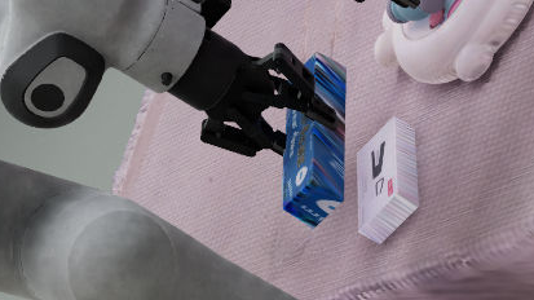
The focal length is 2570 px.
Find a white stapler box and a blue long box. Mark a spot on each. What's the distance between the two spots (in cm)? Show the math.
White stapler box: at (382, 166), depth ≈ 257.8 cm
Blue long box: at (314, 202), depth ≈ 250.9 cm
Offset in the image plane ≈ 7.4 cm
Depth offset = 257.8 - 250.9 = 6.9 cm
Distance = sqrt(offset in the image plane^2 + depth offset^2) = sqrt(7.4^2 + 6.9^2) = 10.1 cm
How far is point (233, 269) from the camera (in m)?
2.24
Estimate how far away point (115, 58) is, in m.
2.48
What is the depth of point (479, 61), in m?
2.54
